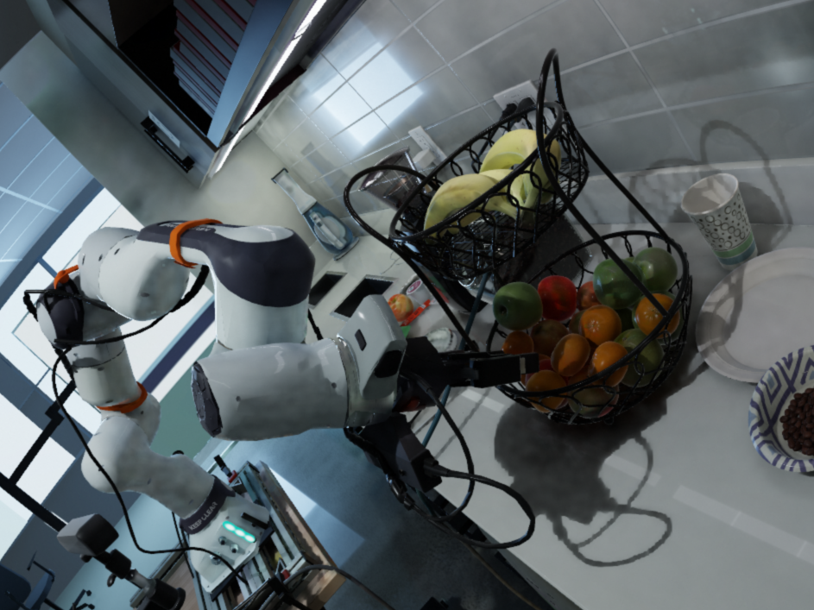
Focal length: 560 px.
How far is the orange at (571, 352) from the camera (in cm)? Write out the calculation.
Actual size ≈ 5.3 cm
Edge pixels: (559, 373), (581, 336)
Size in the image = √((581 − 559)² + (373 − 336)²) = 43 px
Depth = focal length × actual size ÷ size in the image = 560 × 5.3 ÷ 43 = 69.0 cm
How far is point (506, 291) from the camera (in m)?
0.773
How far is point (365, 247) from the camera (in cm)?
212.9
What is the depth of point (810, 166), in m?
0.543
